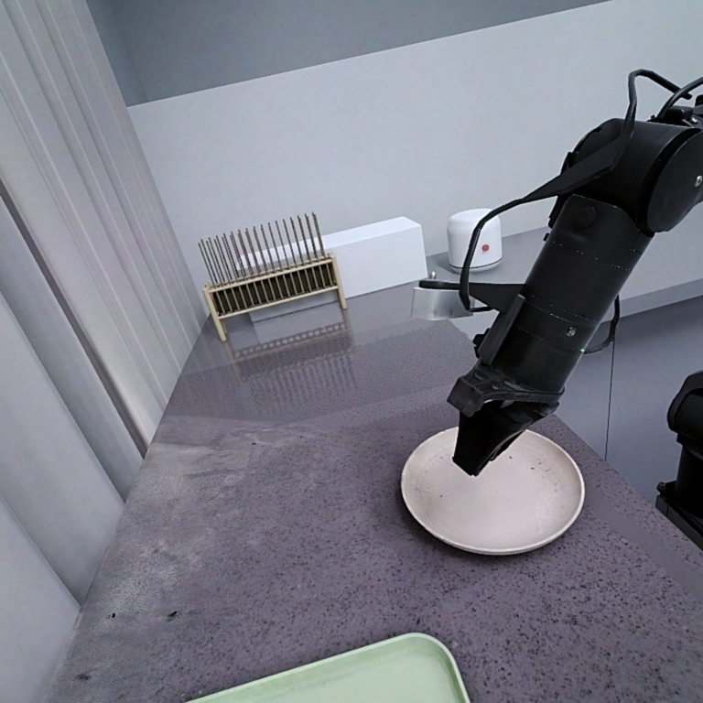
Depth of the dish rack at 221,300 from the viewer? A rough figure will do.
1.1 m.

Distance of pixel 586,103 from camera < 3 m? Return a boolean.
True

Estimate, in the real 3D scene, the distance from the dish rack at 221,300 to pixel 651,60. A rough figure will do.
1.5 m.

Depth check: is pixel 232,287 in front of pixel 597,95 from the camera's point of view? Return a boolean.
True

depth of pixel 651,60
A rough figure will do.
1.3 m.

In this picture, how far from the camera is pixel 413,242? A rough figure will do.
1.2 m.

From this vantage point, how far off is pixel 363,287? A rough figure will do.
1.2 m.

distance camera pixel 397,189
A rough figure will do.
1.3 m.

